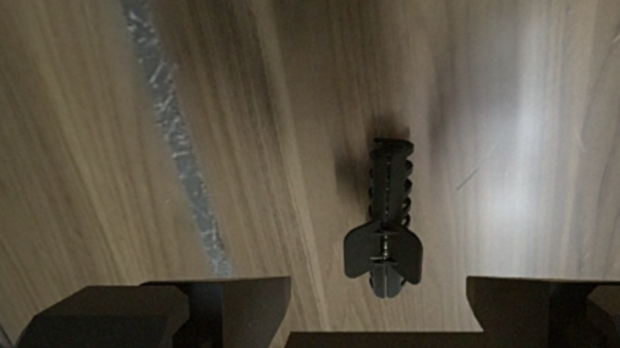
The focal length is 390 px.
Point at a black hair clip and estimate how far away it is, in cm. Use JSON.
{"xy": [365, 244], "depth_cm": 22.2}
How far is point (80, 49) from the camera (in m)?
0.253
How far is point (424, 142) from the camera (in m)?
0.242
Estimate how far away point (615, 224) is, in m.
0.243
